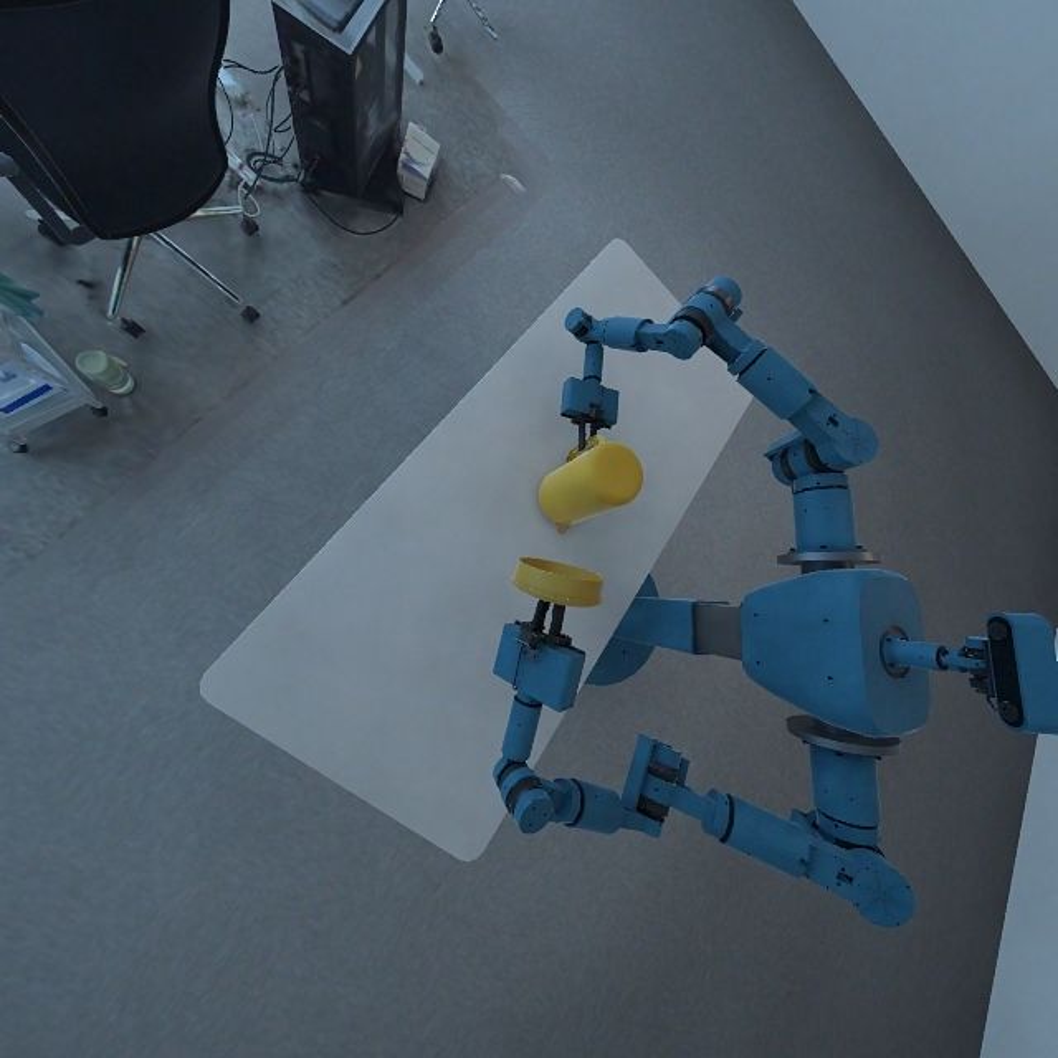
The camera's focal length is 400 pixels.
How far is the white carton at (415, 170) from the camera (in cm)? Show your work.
Actual size ~ 26.6 cm
Opposite edges: (410, 193), (426, 134)
Size in the image = sqrt((426 - 410)**2 + (193 - 134)**2) = 61 px
Distance = focal length * actual size / size in the image = 400 * 26.6 / 61 = 174.4 cm
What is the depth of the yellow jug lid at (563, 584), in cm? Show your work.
Actual size ~ 13.6 cm
Opposite edges: (514, 572), (601, 594)
Size in the image = sqrt((601 - 514)**2 + (594 - 572)**2) = 90 px
Distance = focal length * actual size / size in the image = 400 * 13.6 / 90 = 60.4 cm
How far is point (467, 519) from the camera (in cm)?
98.4
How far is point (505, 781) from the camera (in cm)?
60.7
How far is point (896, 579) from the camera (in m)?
0.731
